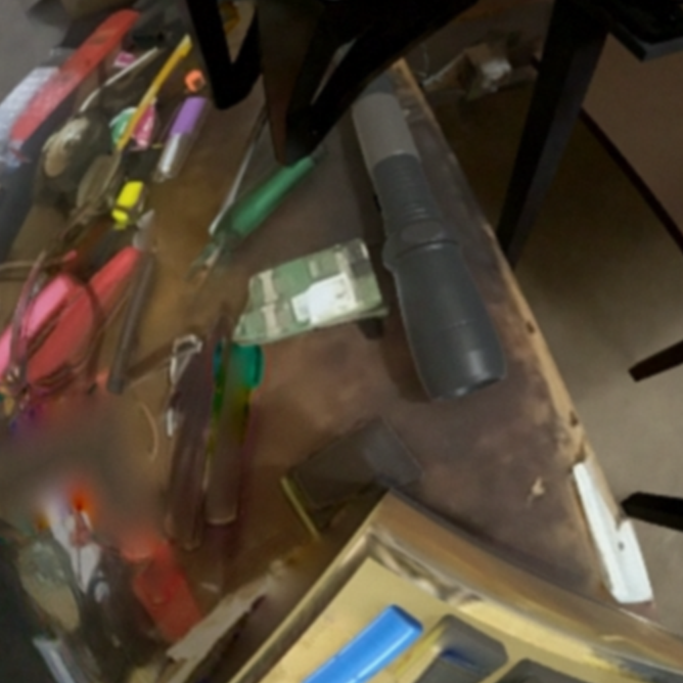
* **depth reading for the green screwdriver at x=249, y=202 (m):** 0.229
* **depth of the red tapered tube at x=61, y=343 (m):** 0.234
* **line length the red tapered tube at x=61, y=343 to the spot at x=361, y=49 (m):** 0.230
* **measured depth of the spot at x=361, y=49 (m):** 0.113
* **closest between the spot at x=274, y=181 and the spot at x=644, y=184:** spot at x=274, y=181
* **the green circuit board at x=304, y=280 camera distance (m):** 0.217
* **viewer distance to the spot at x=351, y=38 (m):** 0.080
